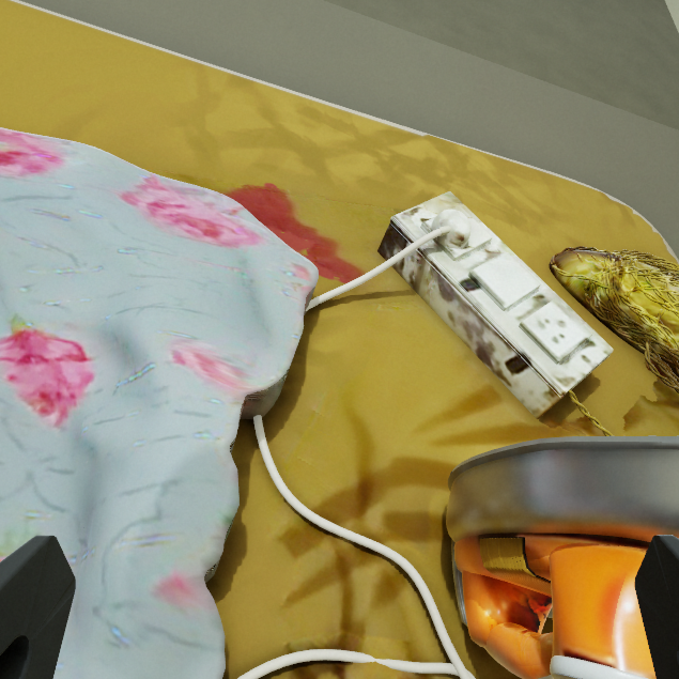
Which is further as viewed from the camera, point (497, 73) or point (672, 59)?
point (672, 59)

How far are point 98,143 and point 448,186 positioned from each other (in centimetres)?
35.5

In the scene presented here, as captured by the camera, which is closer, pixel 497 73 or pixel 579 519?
pixel 579 519

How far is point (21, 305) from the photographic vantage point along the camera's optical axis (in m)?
0.43

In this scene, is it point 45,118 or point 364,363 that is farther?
point 45,118

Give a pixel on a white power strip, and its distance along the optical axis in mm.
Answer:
(465, 298), 513 mm

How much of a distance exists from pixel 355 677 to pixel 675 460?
0.23 metres

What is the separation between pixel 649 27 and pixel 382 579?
1.18 meters

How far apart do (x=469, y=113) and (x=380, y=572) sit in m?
0.60

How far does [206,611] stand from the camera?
1.084ft

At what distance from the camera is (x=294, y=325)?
434mm

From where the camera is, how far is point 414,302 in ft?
1.80

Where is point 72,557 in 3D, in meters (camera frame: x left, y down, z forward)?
(0.156, 0.128, 0.350)

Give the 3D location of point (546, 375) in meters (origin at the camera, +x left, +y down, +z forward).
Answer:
(-0.170, 0.030, 0.481)

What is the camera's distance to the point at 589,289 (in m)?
0.60

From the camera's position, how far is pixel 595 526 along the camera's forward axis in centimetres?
24.9

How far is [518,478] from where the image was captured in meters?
0.29

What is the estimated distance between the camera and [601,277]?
0.59 m
